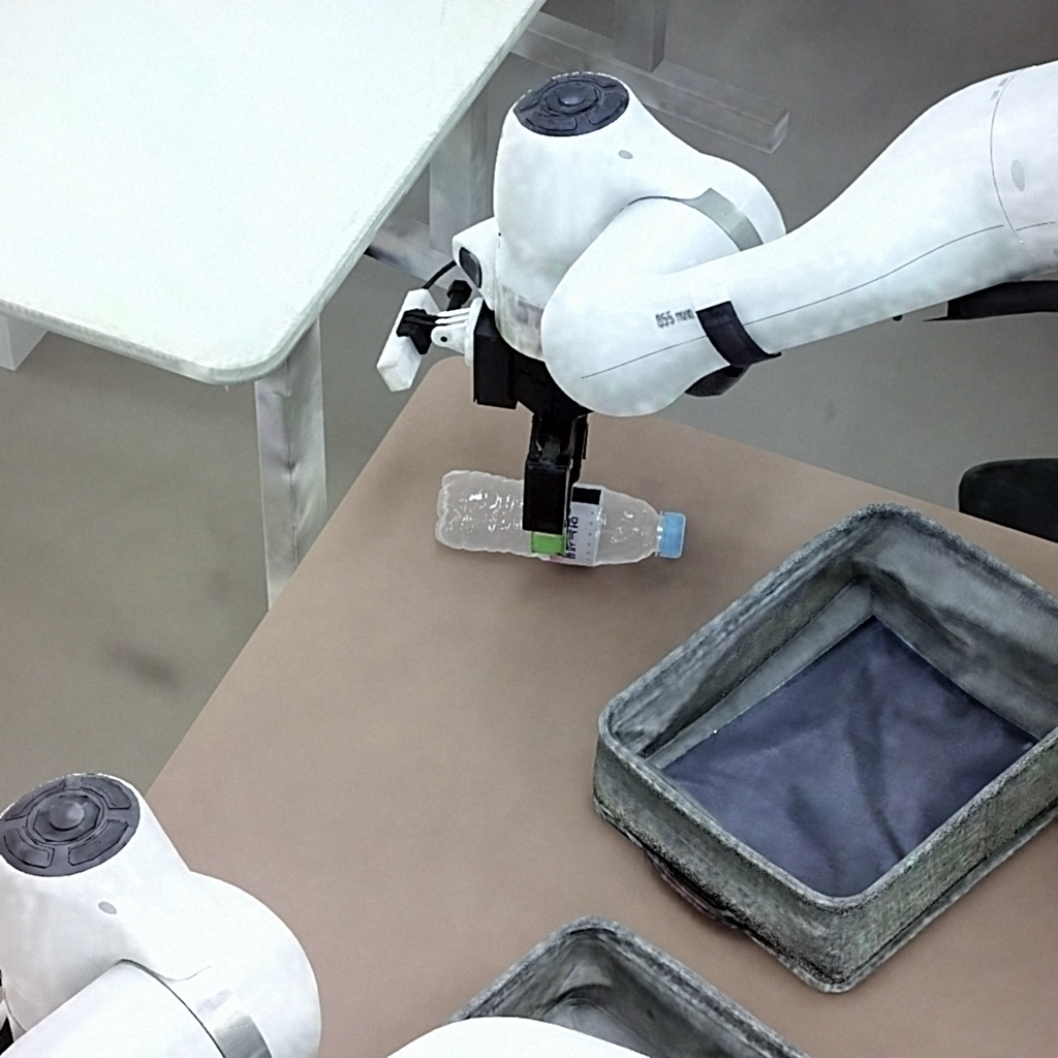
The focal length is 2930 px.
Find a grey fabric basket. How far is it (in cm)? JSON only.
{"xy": [822, 842], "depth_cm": 185.1}
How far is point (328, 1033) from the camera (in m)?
1.75
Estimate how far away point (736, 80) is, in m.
3.81
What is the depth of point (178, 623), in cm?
314.8
